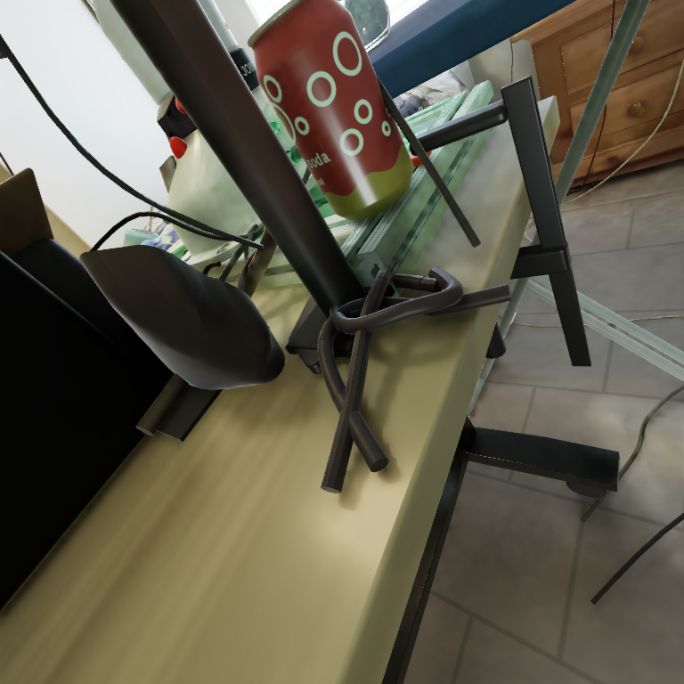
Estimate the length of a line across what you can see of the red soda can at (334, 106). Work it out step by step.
True span: about 6.1 cm
Opposite edges: (285, 127), (380, 88)
Apparent span = sqrt((380 - 285)^2 + (127 - 88)^2) = 103 px
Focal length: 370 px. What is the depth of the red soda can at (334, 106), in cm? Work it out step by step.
Distance from the camera = focal length * true span / apparent span = 370 * 6.1 / 103 = 21.9 cm
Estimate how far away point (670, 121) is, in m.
1.29
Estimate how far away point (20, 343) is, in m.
0.22
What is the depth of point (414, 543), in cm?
14.5
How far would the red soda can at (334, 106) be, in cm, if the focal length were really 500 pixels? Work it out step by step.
Distance from the camera = focal length * true span / apparent span = 500 * 6.1 / 103 = 29.6 cm
